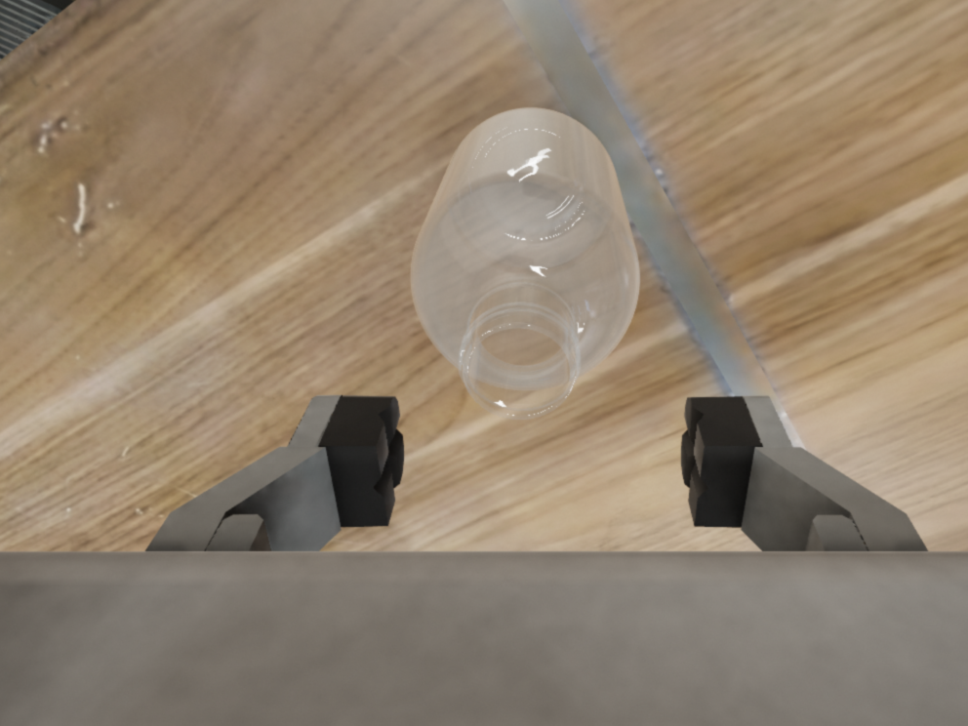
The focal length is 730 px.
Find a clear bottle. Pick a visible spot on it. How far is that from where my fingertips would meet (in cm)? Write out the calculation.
Where the fingertips would meet: pixel (542, 421), depth: about 14.0 cm
Clear bottle: pixel (542, 309), depth: about 15.9 cm
Forward = object depth - fingertip depth = 15.9 - 14.0 = 1.9 cm
Right of the fingertips: about 0.0 cm
Down from the fingertips: about -2.2 cm
Total distance = sqrt(forward^2 + right^2 + down^2) = sqrt(1.9^2 + 0.0^2 + (-2.2)^2) = 2.9 cm
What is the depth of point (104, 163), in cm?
27.6
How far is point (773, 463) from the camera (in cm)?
11.5
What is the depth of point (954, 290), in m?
0.304
